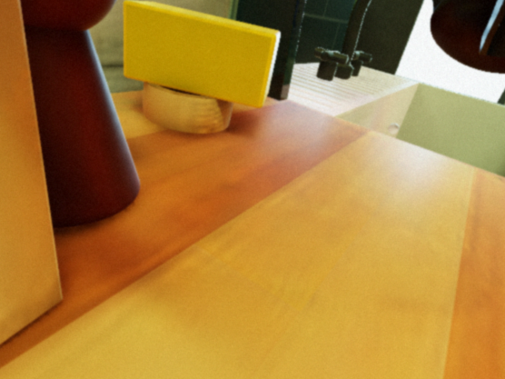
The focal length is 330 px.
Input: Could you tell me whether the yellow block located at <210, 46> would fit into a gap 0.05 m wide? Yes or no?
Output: Yes
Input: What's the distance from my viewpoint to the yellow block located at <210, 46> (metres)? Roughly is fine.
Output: 0.13 m
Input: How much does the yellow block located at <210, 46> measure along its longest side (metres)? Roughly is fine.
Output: 0.06 m
